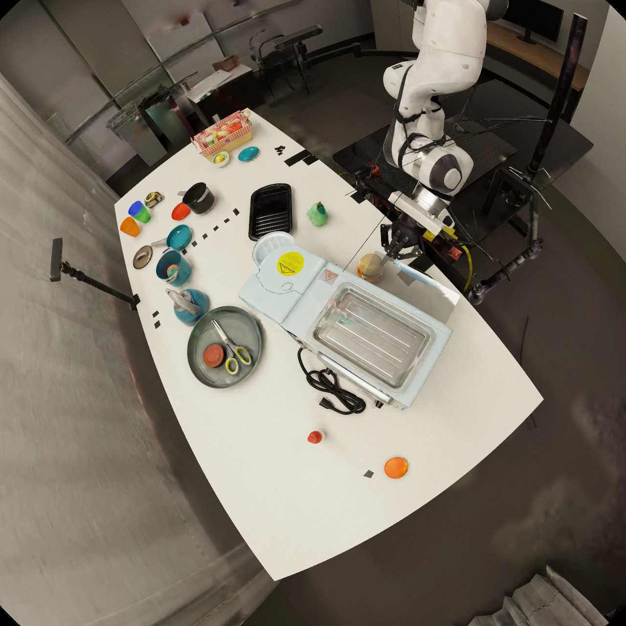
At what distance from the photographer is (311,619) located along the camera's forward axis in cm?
104.0

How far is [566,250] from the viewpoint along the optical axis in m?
1.433

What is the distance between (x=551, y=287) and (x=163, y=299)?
205.2cm

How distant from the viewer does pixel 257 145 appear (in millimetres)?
1164

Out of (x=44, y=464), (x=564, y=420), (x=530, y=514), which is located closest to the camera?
(x=44, y=464)

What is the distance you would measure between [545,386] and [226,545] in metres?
1.740

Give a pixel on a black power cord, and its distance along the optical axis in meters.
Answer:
[333, 387], 0.748 meters

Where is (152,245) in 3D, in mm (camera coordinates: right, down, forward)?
(-655, -274, 1061)

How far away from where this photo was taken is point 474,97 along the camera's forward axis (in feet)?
3.349

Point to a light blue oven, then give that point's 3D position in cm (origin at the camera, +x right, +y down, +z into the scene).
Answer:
(284, 279), at (-6.2, -7.3, 65.1)

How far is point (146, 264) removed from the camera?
1.061 metres

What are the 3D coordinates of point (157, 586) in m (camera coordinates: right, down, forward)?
(-0.444, 0.780, 0.496)

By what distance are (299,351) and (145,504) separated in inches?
29.39

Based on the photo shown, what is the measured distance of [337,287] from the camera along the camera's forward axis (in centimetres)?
62.5

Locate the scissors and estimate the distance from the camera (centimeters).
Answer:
(233, 346), 84.0 centimeters

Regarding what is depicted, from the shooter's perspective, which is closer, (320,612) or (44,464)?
(44,464)

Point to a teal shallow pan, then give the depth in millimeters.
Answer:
(178, 235), 1065 millimeters

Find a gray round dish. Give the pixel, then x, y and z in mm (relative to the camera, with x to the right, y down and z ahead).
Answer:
(237, 326), at (-226, 41, 871)

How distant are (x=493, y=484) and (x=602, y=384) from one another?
3.018 ft

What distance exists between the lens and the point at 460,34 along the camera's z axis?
0.854 ft

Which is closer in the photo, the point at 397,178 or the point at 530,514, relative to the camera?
the point at 397,178

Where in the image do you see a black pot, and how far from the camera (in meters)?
[200, 192], 1.079 meters

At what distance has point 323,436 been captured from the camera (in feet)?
2.212
